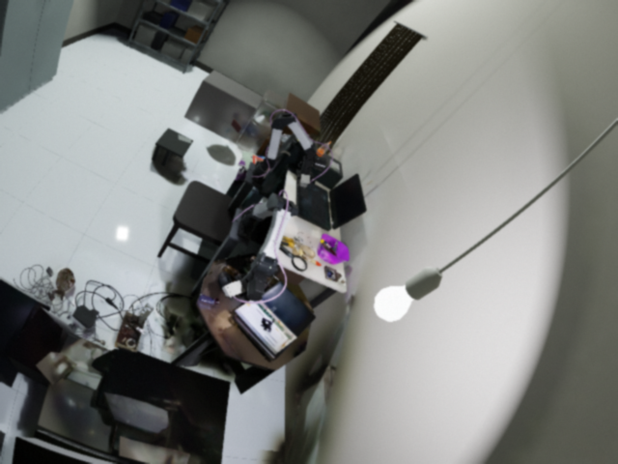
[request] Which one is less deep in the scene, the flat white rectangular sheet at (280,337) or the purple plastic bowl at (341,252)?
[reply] That would be the flat white rectangular sheet.
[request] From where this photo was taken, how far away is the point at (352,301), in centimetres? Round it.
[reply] That's 172 cm.
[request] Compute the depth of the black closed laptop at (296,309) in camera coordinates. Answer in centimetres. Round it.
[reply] Its depth is about 146 cm.
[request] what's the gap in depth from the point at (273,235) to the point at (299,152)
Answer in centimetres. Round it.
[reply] Roughly 97 cm.
